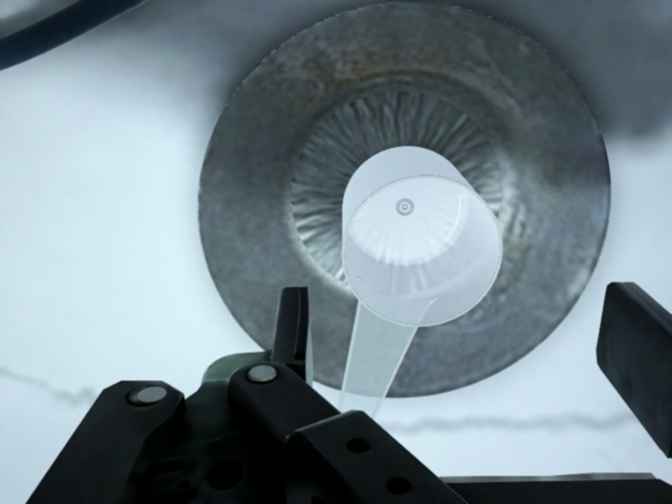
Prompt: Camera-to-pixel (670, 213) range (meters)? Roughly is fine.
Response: 0.25 m

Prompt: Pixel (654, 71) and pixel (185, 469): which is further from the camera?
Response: pixel (654, 71)

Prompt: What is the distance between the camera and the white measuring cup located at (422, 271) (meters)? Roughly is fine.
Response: 0.25 m

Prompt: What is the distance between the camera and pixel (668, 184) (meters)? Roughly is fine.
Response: 0.25 m

